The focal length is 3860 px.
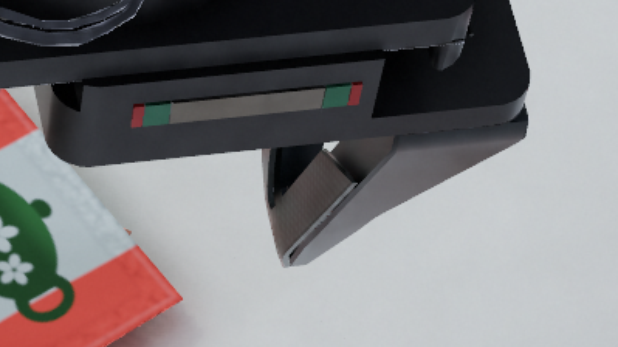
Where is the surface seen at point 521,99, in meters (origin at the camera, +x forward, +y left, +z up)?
(0.562, -0.031, 0.011)

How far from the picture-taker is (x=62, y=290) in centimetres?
75.8

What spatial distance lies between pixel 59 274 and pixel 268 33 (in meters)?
0.231

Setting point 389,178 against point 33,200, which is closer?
point 389,178

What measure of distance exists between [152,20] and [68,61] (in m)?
0.013

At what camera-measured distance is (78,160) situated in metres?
0.549

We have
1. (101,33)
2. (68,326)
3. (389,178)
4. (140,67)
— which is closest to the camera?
(101,33)

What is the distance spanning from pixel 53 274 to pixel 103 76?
0.747ft

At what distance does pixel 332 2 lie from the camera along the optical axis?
0.540m

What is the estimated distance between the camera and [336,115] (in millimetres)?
552

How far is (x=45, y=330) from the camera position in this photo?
0.752 meters

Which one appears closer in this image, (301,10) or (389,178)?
(301,10)

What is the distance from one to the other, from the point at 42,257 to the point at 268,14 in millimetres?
232

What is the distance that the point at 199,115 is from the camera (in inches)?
21.41

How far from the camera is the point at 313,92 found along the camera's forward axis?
1.788 feet

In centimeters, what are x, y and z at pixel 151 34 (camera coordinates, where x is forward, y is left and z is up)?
(53.3, 2.2, 1.9)

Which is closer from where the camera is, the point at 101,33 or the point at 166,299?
the point at 101,33

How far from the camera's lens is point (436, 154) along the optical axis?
569mm

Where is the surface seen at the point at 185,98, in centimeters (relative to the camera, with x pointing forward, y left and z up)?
(54.1, 1.7, 1.1)

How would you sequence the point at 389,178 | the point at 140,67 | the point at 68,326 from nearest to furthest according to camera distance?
the point at 140,67 < the point at 389,178 < the point at 68,326

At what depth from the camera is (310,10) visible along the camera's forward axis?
53.9cm

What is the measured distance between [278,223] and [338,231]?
0.016 meters

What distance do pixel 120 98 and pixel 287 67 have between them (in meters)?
0.024
